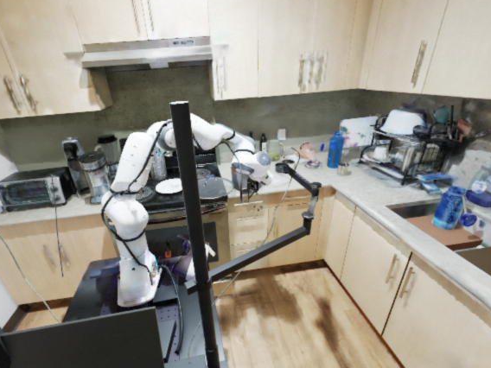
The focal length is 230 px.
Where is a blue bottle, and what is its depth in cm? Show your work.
Location: (447, 218)
Endpoints: (450, 229), (465, 189)
Size in the image = √((465 − 450)² + (229 − 189)²) = 43 px
Real size ≈ 23.4 cm
Distance = focal length × real size ÷ size in the image = 230 × 23.4 ÷ 43 = 125.2 cm
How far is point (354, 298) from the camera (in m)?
1.558
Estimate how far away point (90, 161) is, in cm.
141.9
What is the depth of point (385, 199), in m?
1.342
